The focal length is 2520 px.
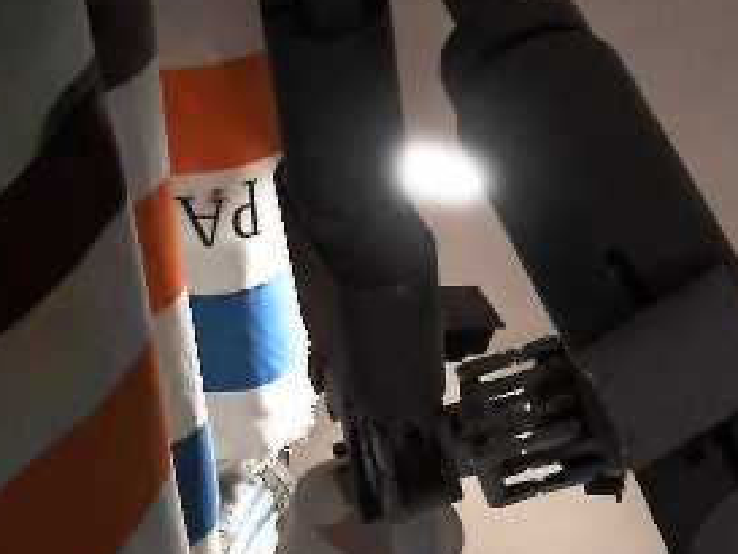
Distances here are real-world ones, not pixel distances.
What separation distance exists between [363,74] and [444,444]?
0.632 ft

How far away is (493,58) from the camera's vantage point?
84.5 centimetres

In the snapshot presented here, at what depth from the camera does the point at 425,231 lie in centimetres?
98.3

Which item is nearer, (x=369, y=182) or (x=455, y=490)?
(x=369, y=182)

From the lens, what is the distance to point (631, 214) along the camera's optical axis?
0.760 m

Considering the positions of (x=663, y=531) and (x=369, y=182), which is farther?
(x=369, y=182)

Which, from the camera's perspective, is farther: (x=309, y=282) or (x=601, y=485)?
(x=601, y=485)

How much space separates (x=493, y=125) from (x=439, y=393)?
23.8 cm

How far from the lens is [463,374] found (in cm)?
122.7

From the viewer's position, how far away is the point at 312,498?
3.984 feet

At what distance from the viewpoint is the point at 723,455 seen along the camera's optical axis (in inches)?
29.12

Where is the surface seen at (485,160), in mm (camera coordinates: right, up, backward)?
(37, 37, -806)

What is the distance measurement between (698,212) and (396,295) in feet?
0.726

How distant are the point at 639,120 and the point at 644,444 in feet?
0.365

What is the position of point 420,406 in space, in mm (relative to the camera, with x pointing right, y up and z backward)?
(21, -53, -1017)

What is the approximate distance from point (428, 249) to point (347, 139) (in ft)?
0.210

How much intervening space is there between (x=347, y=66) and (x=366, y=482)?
0.272 m

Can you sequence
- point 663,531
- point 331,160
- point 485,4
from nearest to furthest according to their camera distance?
point 663,531 < point 485,4 < point 331,160

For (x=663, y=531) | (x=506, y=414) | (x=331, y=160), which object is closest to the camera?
(x=663, y=531)

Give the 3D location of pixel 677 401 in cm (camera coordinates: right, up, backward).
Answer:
(9.1, -3.7, -74.1)

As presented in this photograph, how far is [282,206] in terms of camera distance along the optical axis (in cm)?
101.2

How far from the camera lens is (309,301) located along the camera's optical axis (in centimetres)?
103.2

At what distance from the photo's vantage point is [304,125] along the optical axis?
36.88 inches
